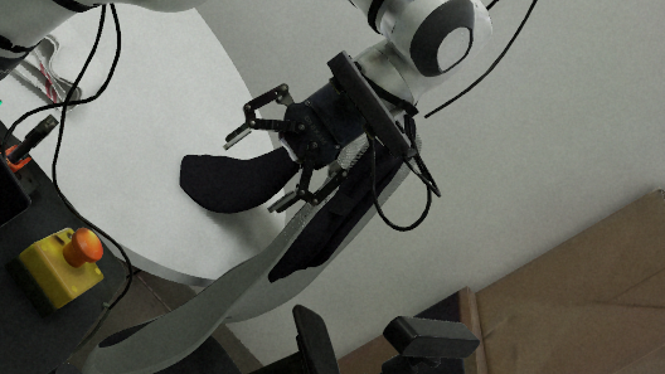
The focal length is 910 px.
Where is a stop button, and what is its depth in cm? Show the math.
Pixel: (51, 273)
Edge pixels: (22, 291), (99, 240)
Apparent span = sqrt((99 - 22)^2 + (291 - 240)^2) = 92 px
Physical span ≈ 9.9 cm
Depth = focal length * physical span / apparent span = 910 * 9.9 / 92 = 97.9 cm
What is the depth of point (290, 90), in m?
2.313
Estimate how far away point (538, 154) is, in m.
2.279
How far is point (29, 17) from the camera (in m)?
0.806
